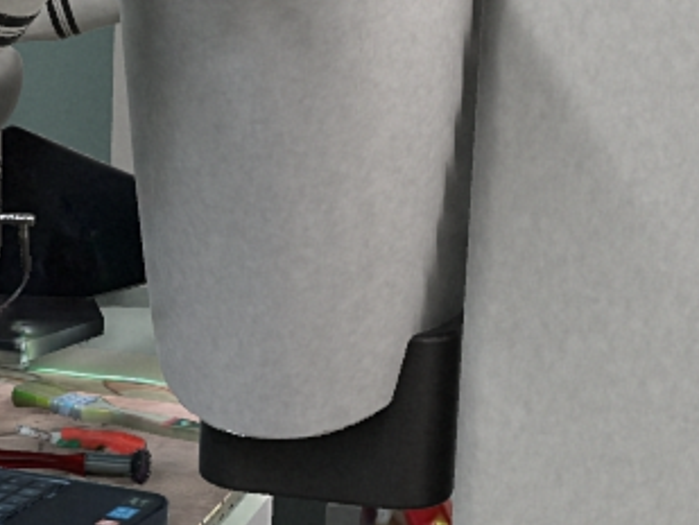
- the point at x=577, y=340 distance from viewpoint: 77 centimetres
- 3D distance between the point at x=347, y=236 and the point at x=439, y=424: 12 centimetres
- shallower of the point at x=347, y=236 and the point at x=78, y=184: The point at x=347, y=236
